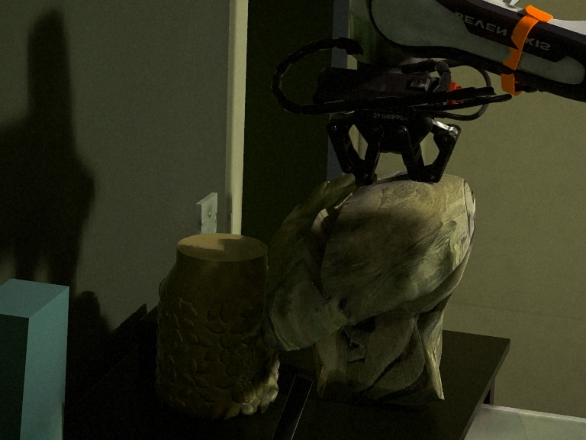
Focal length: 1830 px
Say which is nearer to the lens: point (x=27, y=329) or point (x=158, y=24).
point (x=27, y=329)

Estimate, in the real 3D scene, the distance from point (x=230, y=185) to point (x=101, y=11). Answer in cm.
57

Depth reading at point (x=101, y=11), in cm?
205

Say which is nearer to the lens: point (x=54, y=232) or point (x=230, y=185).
point (x=54, y=232)

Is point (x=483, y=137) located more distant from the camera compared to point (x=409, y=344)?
Yes.

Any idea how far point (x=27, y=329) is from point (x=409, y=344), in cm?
52

